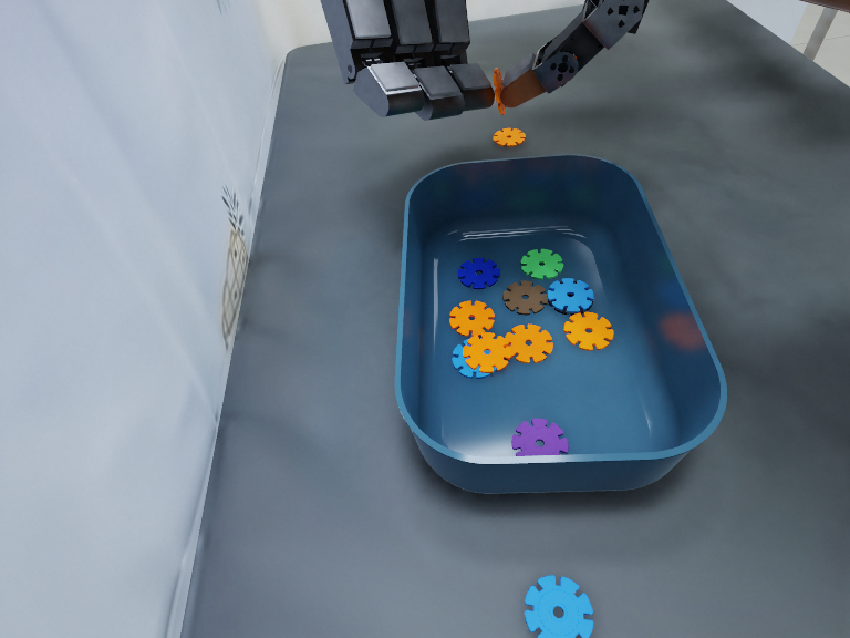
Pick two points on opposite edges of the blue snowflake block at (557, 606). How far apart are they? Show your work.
Actual span ~ 2.7 cm
Edge pixels: (533, 606), (591, 606)
Span in the image = 591 - 533 = 58 px
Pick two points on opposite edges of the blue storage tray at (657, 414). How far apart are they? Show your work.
Actual span ~ 16.4 cm
Edge pixels: (397, 327), (700, 319)
Span in the image = sqrt((700 - 397)**2 + (327 - 319)**2) = 303 px
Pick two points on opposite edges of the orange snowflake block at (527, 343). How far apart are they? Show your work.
Actual span ~ 2.8 cm
Edge pixels: (511, 343), (553, 343)
Span in the image = 553 - 511 = 42 px
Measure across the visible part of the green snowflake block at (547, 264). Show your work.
Actual span ~ 3.2 cm
Edge pixels: (520, 264), (563, 264)
Span in the image = 563 - 520 = 43 px
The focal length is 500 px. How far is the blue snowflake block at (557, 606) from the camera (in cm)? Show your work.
Distance = focal length * actual span / span in the image = 500 * 2.7 / 58 = 23.3 cm
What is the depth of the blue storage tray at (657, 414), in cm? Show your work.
Distance = focal length * actual span / span in the image = 500 * 16.4 / 303 = 27.1 cm
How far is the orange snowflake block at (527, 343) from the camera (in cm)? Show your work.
Distance = focal length * actual span / span in the image = 500 * 2.8 / 42 = 33.3 cm
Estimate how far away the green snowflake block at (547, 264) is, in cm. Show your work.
Distance = focal length * actual span / span in the image = 500 * 3.2 / 43 = 37.2 cm
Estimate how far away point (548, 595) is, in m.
0.240
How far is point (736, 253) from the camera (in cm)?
37.2
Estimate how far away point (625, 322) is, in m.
0.336
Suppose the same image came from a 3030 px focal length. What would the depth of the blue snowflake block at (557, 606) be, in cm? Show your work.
Distance = focal length * actual span / span in the image = 3030 * 2.7 / 58 = 141.1 cm
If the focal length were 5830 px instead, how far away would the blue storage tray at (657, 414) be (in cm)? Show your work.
Distance = focal length * actual span / span in the image = 5830 * 16.4 / 303 = 315.6 cm
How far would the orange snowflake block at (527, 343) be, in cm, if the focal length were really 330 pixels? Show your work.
Distance = focal length * actual span / span in the image = 330 * 2.8 / 42 = 22.0 cm
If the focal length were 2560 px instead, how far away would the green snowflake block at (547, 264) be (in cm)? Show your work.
Distance = focal length * actual span / span in the image = 2560 * 3.2 / 43 = 190.5 cm
